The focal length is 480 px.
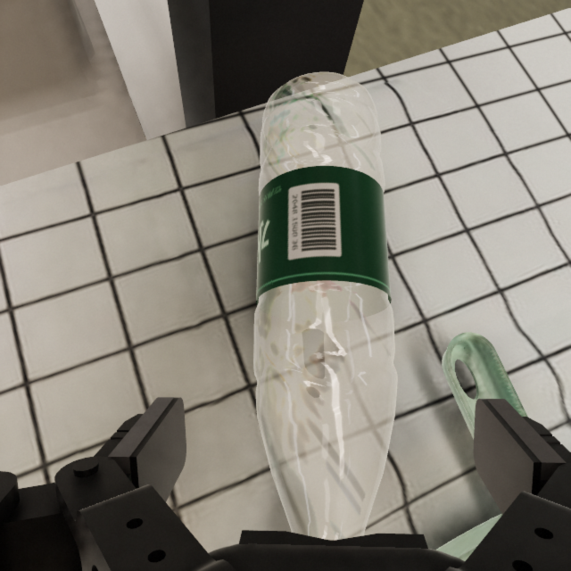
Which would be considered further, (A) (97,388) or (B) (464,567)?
(A) (97,388)

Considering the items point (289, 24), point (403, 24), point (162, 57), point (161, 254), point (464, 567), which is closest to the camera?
point (464, 567)

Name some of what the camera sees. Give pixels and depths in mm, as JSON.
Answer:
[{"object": "clear bottle", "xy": [340, 389], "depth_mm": 176}, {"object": "light green dustpan", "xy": [483, 368], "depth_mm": 220}]

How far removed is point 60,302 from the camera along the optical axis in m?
0.237

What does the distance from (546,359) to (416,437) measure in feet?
0.275

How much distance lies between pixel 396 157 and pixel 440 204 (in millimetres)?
39

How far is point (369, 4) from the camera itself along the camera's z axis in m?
1.339

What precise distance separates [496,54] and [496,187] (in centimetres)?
10.6

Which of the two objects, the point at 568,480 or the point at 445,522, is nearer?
the point at 568,480

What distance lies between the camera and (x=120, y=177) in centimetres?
26.4

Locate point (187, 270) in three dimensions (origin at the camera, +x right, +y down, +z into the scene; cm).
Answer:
(-5.1, -0.8, 24.9)

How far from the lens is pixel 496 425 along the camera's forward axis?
121 mm

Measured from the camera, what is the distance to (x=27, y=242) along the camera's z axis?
24.6 centimetres

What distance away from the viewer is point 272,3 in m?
0.380

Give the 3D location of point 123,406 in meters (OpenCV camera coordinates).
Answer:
(-0.075, 0.056, 0.223)

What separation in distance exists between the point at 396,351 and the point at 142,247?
142 millimetres

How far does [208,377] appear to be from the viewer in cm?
23.1

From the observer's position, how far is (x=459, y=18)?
1.354m
